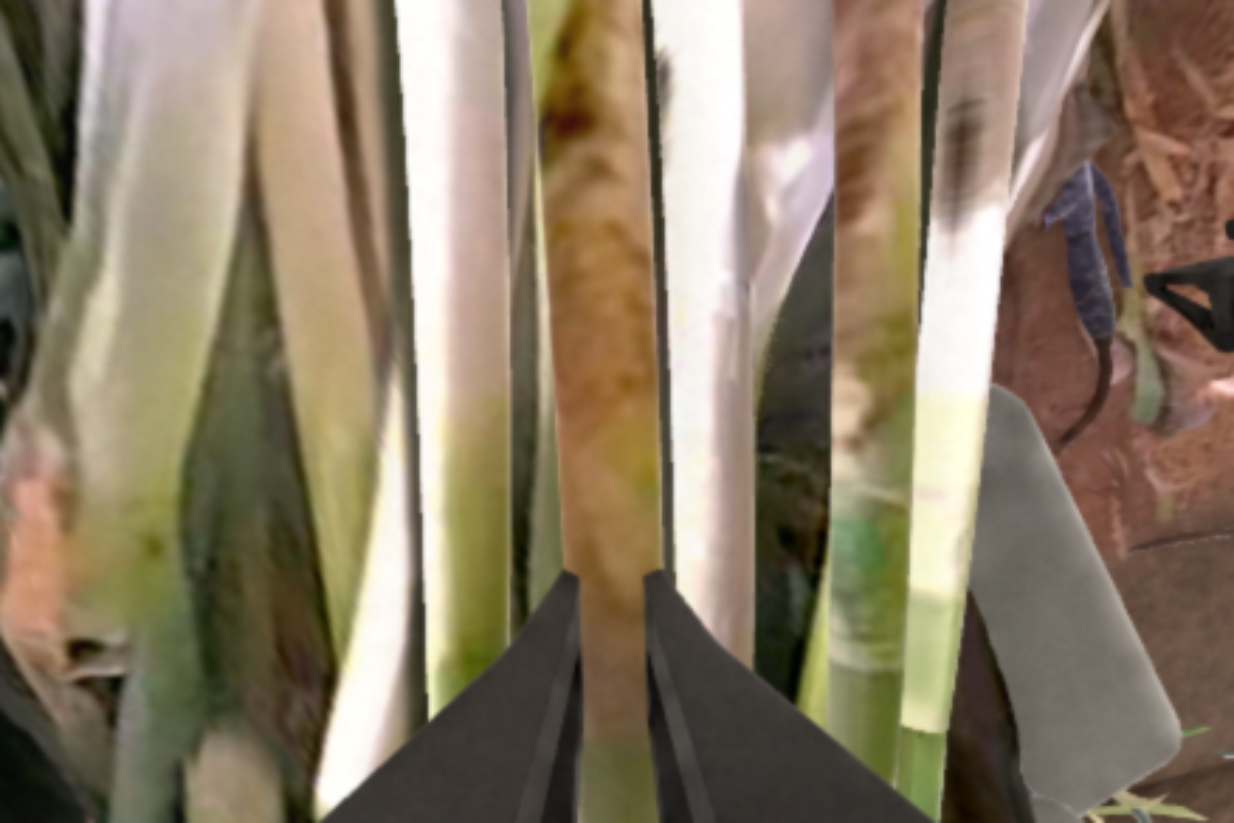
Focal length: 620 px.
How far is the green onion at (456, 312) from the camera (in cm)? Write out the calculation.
Actual size ≈ 1.8 cm
Opposite edges: (414, 315), (509, 310)
Size in pixels = √((509 - 414)² + (315 - 310)²) = 95 px
Depth = focal length · actual size / size in pixels = 620 · 1.8 / 95 = 11.7 cm
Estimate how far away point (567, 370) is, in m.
0.10
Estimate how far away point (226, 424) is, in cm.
15.4
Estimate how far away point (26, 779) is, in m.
0.17
